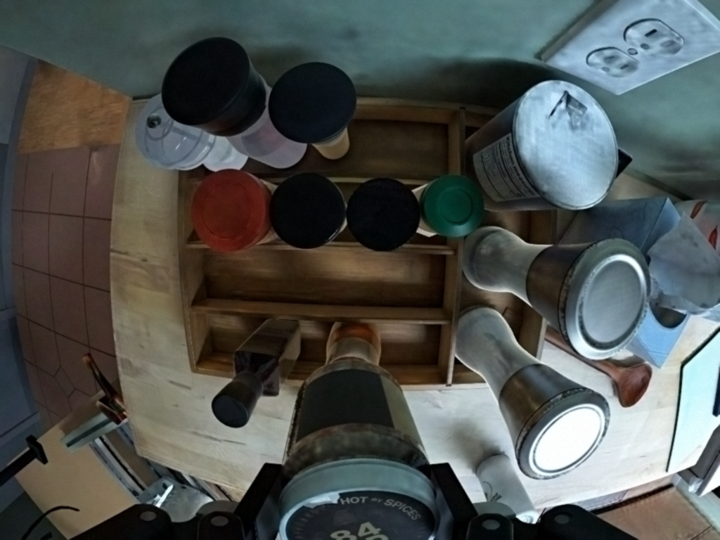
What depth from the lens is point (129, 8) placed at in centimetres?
13.1

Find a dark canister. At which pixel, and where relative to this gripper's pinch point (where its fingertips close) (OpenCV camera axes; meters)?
[536,144], offset (0.108, -0.158, 0.060)

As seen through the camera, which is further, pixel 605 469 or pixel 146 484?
pixel 146 484

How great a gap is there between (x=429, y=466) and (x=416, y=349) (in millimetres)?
238

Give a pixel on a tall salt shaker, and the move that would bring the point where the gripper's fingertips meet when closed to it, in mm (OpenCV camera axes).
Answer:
[486, 325], offset (118, -31, 176)

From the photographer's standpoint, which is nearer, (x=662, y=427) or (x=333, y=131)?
(x=333, y=131)

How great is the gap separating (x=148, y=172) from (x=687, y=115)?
536 mm

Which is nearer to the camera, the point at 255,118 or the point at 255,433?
the point at 255,118

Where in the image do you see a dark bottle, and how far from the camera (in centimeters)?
(270, 350), 25.1 centimeters

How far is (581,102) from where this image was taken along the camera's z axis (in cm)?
16.0

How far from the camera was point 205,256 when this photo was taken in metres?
0.33

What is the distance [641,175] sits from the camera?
30.4 cm

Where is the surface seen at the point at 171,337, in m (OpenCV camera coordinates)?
(-0.233, 0.084, 0.352)

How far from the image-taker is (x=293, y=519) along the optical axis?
0.08 m

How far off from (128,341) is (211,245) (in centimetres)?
28.3

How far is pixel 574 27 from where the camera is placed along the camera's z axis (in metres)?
0.12

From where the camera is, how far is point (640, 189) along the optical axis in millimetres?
305

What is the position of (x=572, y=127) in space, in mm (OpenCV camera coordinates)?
(135, -91, 164)

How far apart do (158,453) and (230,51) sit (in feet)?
1.75

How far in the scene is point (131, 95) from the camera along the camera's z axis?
1.023 feet
